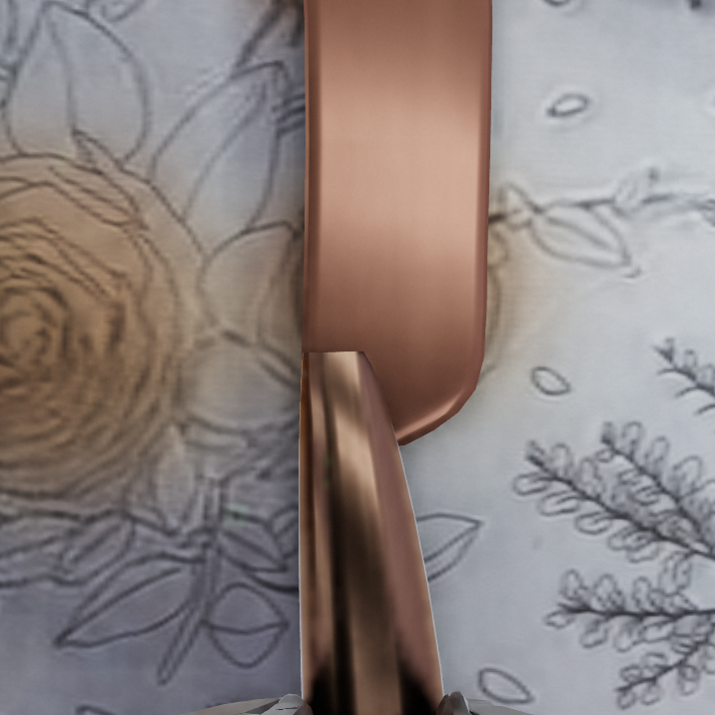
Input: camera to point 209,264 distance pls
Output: 12.6 cm
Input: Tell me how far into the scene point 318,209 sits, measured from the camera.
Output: 10.4 cm
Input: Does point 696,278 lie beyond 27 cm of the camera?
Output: no
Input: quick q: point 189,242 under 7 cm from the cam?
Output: no
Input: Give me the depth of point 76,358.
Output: 12.6 cm
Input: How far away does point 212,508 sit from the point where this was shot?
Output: 12.9 cm
